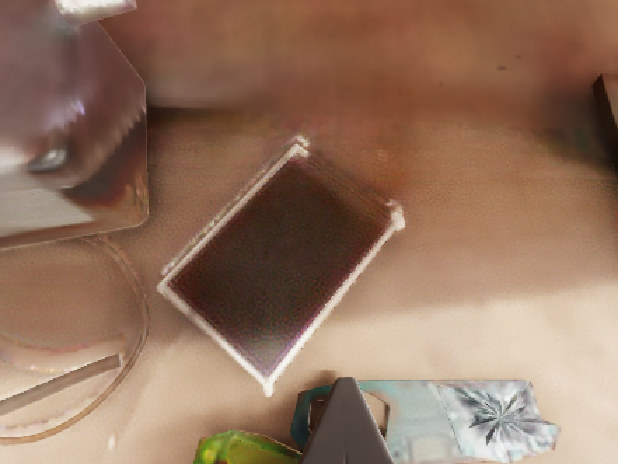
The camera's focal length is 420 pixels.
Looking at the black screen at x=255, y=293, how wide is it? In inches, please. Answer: 2.3 in.
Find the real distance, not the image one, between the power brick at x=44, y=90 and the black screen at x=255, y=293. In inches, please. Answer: 2.7 in.
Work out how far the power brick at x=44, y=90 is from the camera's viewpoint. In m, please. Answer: 0.096 m.
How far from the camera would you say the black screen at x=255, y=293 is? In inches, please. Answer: 4.5 in.
